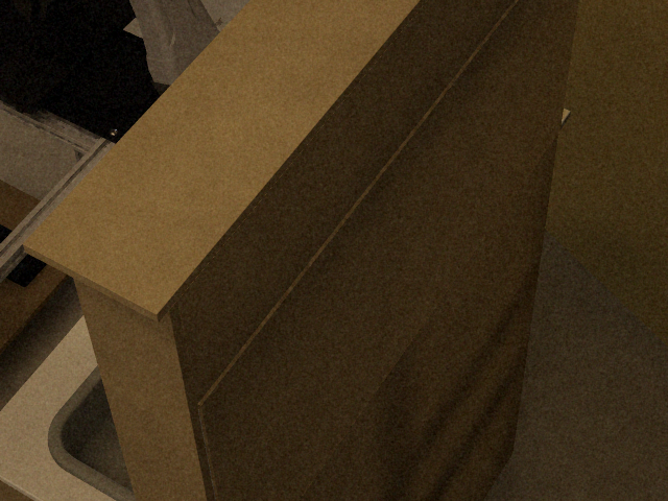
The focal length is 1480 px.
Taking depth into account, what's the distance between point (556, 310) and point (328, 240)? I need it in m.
1.20 meters
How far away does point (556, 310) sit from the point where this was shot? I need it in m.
2.24 meters
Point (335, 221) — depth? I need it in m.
1.10 meters
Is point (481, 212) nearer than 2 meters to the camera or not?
yes
